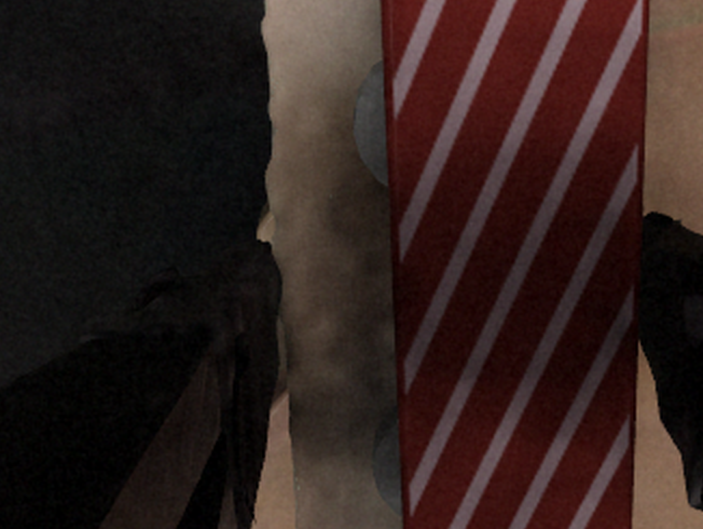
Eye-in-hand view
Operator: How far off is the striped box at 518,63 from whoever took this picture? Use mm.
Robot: 116 millimetres
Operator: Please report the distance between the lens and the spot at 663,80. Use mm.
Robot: 173 millimetres
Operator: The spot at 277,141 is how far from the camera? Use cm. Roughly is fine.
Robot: 13 centimetres
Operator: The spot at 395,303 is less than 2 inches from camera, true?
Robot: No
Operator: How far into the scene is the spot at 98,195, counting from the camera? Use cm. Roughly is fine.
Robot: 30 centimetres
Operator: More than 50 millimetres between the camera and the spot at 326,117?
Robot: Yes
